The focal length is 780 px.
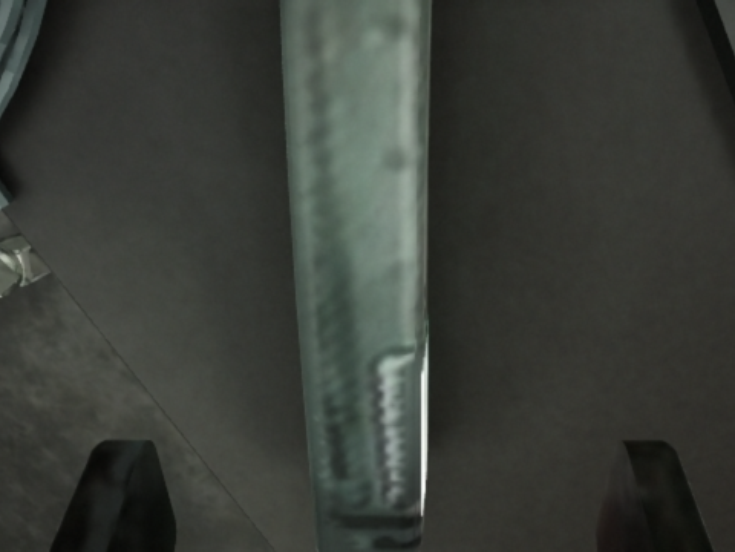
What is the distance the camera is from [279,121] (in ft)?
0.56

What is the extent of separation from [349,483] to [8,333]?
1.03m

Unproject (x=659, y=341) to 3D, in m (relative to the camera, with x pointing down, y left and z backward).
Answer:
(0.016, -0.072, -0.190)

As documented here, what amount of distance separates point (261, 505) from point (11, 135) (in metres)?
0.12

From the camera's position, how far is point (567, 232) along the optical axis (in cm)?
17.9

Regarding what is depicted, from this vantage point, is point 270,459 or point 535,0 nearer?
point 535,0

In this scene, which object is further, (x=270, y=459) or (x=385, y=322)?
(x=270, y=459)

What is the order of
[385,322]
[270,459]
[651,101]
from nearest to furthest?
[385,322] < [651,101] < [270,459]

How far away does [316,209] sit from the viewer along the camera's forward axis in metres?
0.14

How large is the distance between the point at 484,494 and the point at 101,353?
0.96m

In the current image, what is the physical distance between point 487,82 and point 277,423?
0.10 m

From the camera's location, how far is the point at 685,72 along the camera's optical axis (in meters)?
0.16

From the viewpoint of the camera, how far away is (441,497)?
0.702 feet

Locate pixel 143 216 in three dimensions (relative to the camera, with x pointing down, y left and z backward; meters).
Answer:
(-0.014, 0.052, -0.183)

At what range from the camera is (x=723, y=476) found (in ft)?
0.68

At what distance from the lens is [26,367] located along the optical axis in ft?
3.60

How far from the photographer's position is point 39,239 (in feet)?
0.61
